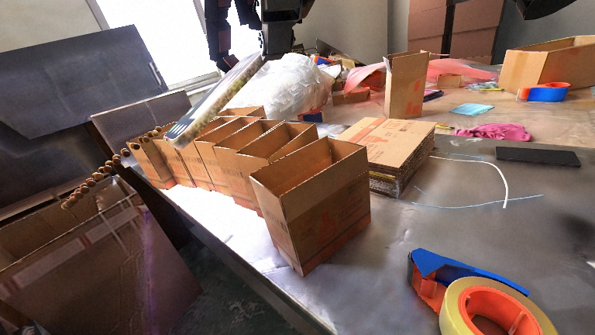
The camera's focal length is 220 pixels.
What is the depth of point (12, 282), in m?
0.709
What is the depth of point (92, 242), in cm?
87.2
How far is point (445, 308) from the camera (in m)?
0.302
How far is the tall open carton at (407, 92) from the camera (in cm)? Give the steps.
True size ≈ 32.3 cm
Edge pixels: (407, 51), (408, 118)
Size in the image = √((408 − 407)² + (118 − 51)²) = 67 px
Distance from the camera = focal length × true size ÷ size in the image = 220 × 32.3 ÷ 67 = 106.1 cm
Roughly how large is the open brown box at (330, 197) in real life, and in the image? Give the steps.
True size ≈ 23.7 cm
Edge pixels: (268, 229), (369, 179)
Size in the image = √((369 − 268)² + (229 − 179)²) = 113 px
